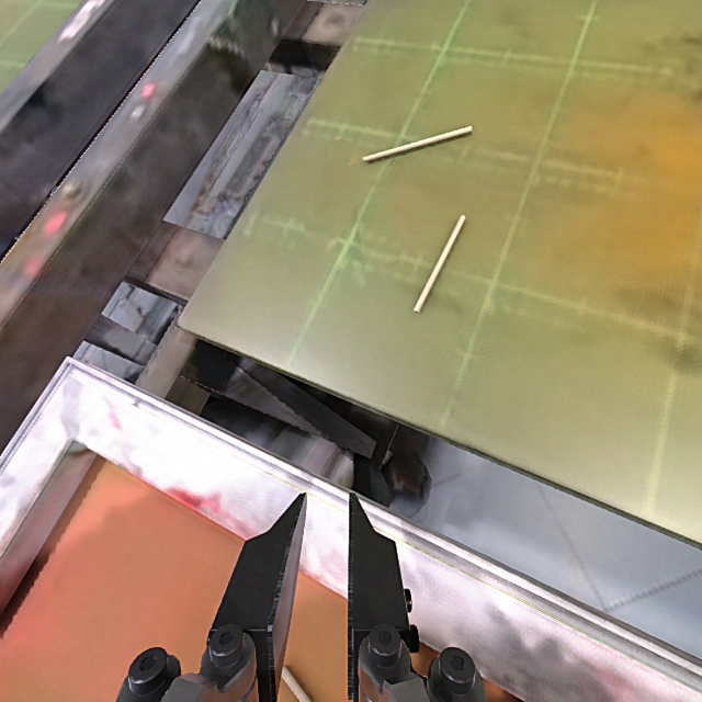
how far left or right do the fingers have to go to be in line with the point at (x=386, y=34)
Spell it out.
Answer: forty-one millimetres to the right
Tell me the along-axis distance from the gripper's tips to the small stick at (x=429, y=283). Spell it out.
Answer: one hundred twelve millimetres
How far must the end effector travel sideways and vertically to aim directly at the small stick at (x=429, y=283)? Spell it out.
Answer: fifty-eight millimetres to the right, seventy-six millimetres up
Across and up/down, how far is the point at (x=607, y=306) from where the TCP is pointing? Spell it out.
Answer: one hundred fifty-eight millimetres to the right, sixty-three millimetres up
